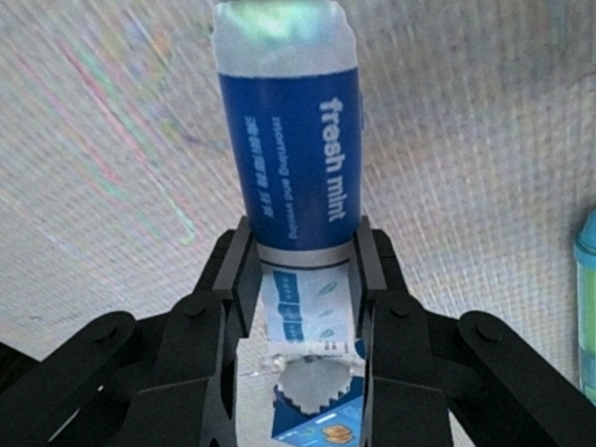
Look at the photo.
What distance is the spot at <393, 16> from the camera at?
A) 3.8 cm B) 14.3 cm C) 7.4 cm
B
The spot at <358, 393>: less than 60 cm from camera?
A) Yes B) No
A
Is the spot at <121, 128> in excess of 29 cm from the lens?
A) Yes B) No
B
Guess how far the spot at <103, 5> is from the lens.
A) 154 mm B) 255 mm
A
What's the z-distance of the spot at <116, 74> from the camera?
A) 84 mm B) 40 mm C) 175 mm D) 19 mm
C
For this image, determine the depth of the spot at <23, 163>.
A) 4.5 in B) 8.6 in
B
